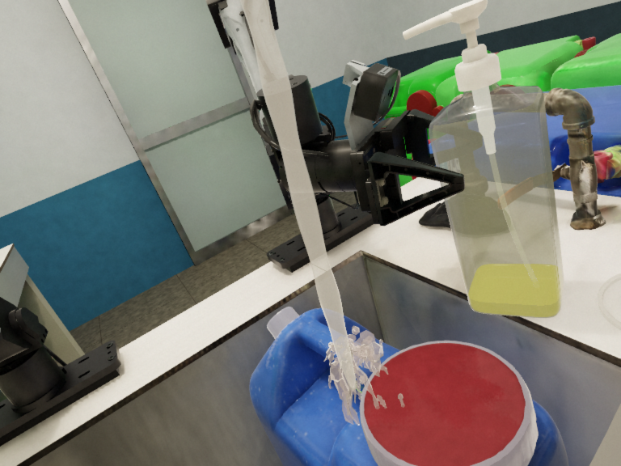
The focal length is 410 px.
How far away from the viewer does the translucent curved strip at <600, 294> sit? No need to be exact.
40 centimetres.
What's the as-the-crow-flies distance from pixel <466, 28> to the translucent curved strip at <600, 294>? No need to be exact.
28 centimetres.
Pixel <272, 408> or pixel <351, 293>, which one's closer?
Pixel <272, 408>.
Say how far the soap pump bottle at <489, 222> is from pixel <272, 408>. No need to be exact.
30 centimetres.
Depth reading at pixel <466, 28>? No need to be exact.
32 centimetres.
Please report the distance between the lens and pixel <340, 455>. No need to be exact.
35 centimetres.
I'm trying to figure out if pixel <397, 442> or pixel <445, 185> is closer to the camera. Which?
Pixel <397, 442>.
Of pixel <297, 324> and the soap pump bottle at <489, 222>, which sits deeper in the scene?
Pixel <297, 324>.
